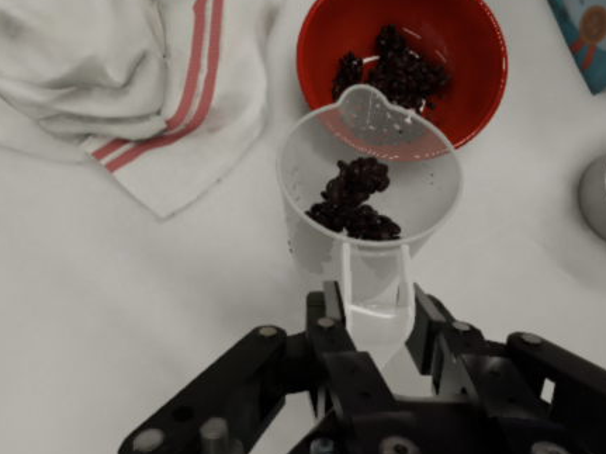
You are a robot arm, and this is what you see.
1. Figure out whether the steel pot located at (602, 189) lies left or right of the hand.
right
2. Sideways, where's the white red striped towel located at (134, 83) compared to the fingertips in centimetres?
left by 16.4 centimetres
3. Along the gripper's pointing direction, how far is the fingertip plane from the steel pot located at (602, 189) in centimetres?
16.1 centimetres
